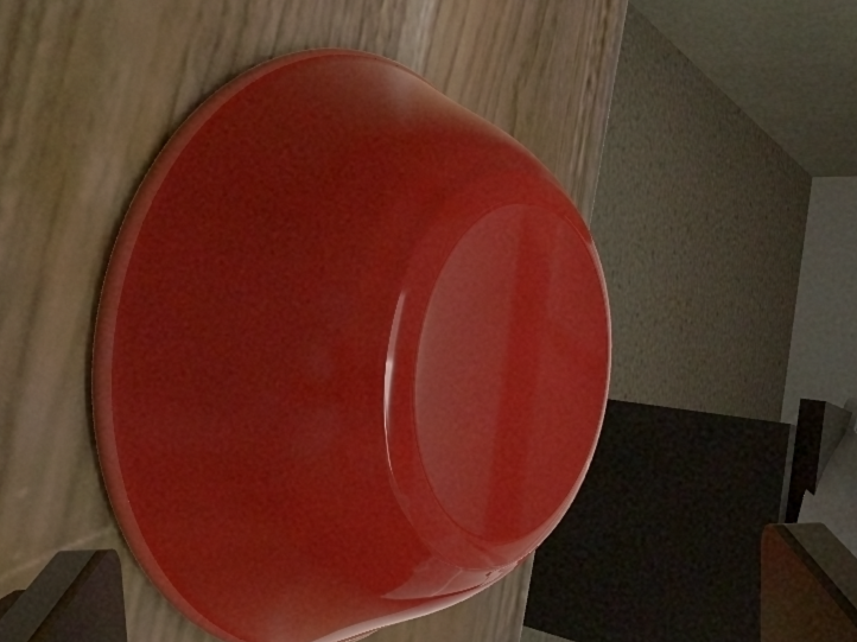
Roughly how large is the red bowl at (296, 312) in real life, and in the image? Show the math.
Actual span ~ 13.5 cm
Edges: (176, 609), (499, 129)
Span in pixels = sqrt((499 - 176)**2 + (609 - 129)**2) = 579 px
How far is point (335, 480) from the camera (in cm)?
22.1
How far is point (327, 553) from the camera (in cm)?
22.9
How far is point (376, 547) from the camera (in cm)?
22.9
